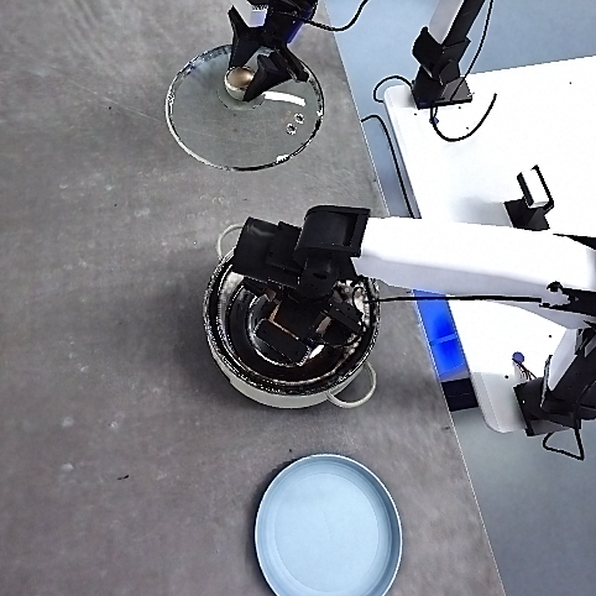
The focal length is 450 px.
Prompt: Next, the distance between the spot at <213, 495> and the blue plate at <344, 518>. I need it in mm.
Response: 187 millimetres

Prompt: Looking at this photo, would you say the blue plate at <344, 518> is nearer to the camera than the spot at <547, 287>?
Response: Nope

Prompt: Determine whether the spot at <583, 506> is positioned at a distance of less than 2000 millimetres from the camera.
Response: Yep

